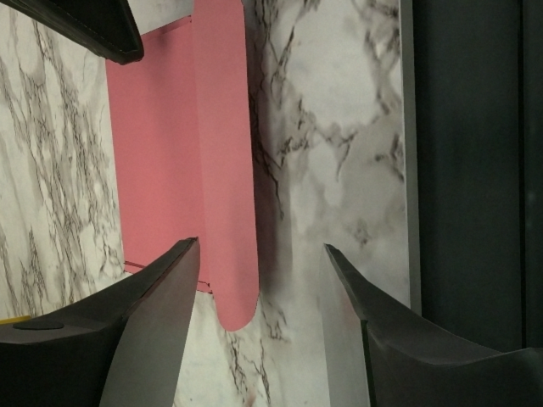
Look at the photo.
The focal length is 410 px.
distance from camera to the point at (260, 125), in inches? 7.6 in
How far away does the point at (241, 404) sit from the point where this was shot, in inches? 9.0 in
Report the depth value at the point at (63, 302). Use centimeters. 37.0 cm
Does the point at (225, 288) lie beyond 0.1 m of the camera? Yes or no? Yes
